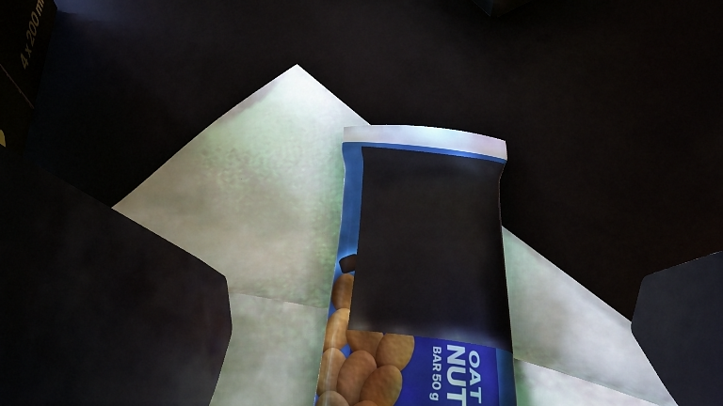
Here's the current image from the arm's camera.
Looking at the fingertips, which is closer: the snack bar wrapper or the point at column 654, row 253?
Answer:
That would be the snack bar wrapper.
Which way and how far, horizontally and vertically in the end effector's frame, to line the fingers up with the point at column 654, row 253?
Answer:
Move the gripper 2.9 in right and 1.3 in down.
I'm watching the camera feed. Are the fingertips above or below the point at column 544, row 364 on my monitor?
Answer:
In the picture, the fingertips are above the point at column 544, row 364.
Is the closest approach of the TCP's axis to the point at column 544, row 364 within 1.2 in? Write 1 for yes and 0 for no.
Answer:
0
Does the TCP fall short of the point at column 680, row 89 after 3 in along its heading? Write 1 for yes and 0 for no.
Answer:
1
